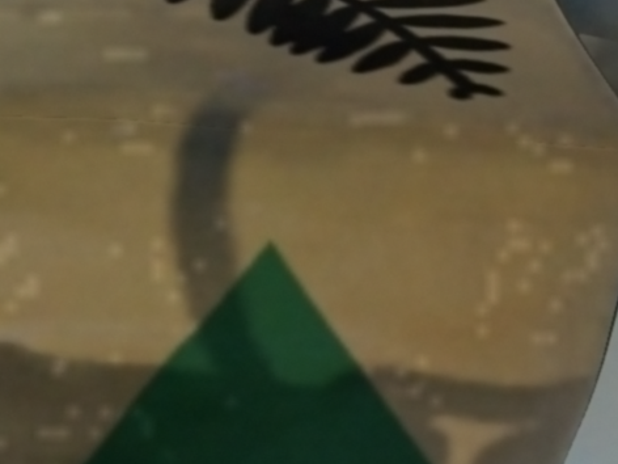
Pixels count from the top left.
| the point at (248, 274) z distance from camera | 95 mm |
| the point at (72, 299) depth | 97 mm |
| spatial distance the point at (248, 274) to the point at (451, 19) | 42 mm |
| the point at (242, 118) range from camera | 90 mm |
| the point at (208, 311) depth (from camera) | 98 mm |
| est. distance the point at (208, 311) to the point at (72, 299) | 15 mm |
